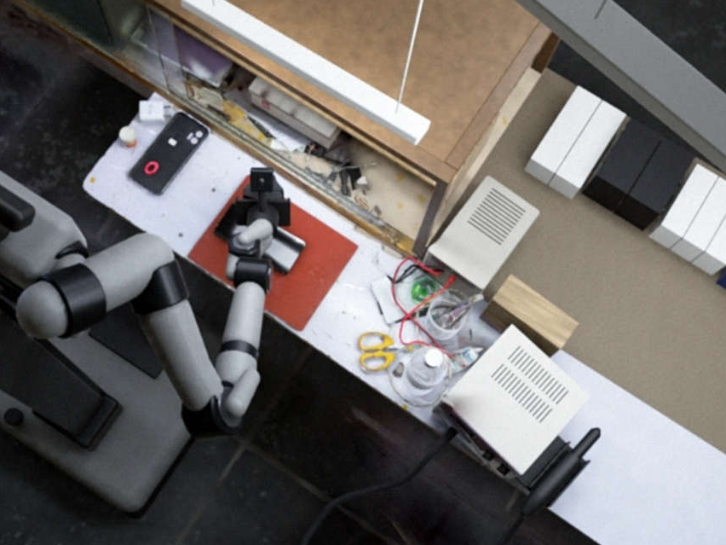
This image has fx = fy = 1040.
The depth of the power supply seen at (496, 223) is 1.93 m.
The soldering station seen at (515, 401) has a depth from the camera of 1.83 m.
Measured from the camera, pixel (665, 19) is 3.05 m away.
